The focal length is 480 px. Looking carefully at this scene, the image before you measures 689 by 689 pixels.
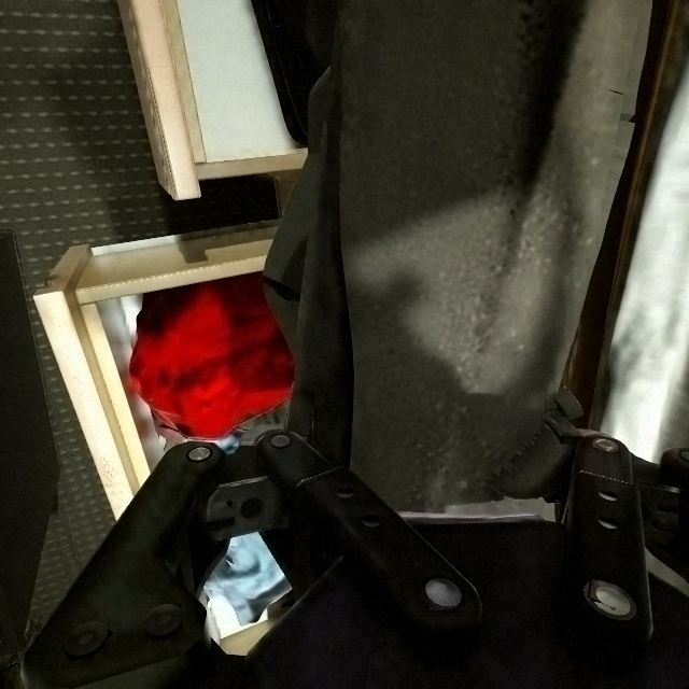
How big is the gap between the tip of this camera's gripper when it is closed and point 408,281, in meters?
0.06

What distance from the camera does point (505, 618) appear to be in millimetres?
75

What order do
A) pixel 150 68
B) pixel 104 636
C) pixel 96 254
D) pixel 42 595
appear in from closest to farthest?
pixel 104 636 → pixel 150 68 → pixel 96 254 → pixel 42 595

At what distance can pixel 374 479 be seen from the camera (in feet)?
0.46

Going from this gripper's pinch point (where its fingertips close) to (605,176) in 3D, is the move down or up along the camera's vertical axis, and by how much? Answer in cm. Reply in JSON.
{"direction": "up", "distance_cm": 6.3}

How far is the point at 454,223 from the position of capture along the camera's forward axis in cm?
12.1

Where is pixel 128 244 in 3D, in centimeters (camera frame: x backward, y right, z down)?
(-48.6, -21.8, -10.1)

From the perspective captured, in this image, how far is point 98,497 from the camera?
1.15m

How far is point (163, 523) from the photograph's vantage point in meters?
0.09

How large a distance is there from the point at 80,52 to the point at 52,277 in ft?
2.39

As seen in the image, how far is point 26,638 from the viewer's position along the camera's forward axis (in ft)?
3.96

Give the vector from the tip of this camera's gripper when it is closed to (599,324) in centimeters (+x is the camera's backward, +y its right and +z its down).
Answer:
(-5.3, 9.7, -2.8)

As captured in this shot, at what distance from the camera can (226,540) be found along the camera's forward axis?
0.383 ft

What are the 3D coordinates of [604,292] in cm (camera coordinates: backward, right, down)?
(-22.0, 11.9, -2.4)

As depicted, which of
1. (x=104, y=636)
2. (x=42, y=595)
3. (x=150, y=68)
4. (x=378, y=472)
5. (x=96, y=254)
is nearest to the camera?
(x=104, y=636)

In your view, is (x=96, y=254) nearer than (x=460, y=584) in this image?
No

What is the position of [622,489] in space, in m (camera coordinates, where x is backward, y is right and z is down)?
(-0.097, 0.056, 0.029)

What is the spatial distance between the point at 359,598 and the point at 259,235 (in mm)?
451

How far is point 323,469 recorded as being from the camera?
4.21 inches

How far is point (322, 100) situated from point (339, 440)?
212 millimetres

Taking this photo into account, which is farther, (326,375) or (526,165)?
(326,375)

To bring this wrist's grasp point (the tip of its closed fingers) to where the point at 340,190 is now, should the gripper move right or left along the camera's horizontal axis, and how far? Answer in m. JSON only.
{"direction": "left", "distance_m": 0.024}

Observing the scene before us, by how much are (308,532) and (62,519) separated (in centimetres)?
128.9

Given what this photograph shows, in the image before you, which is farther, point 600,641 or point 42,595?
point 42,595

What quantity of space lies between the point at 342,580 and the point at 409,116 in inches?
3.91

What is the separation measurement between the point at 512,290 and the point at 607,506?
58mm

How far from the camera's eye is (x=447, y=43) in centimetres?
11.1
